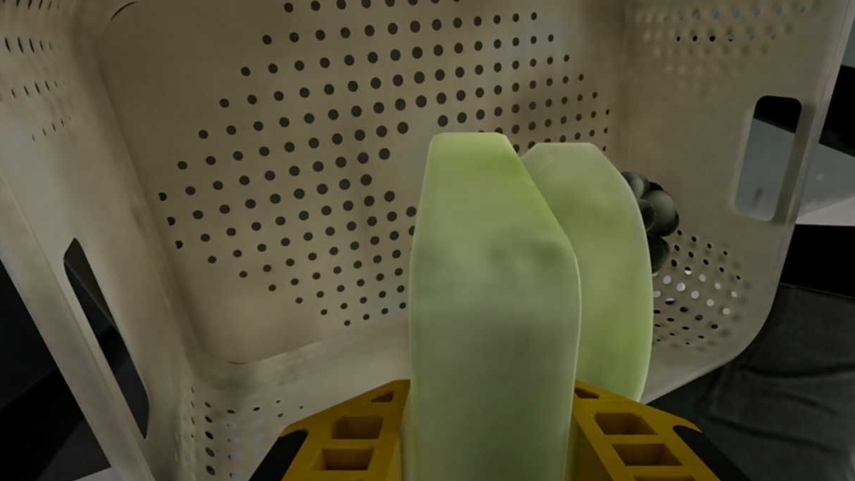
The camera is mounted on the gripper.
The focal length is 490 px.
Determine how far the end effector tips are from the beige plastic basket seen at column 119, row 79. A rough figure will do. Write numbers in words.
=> nine inches
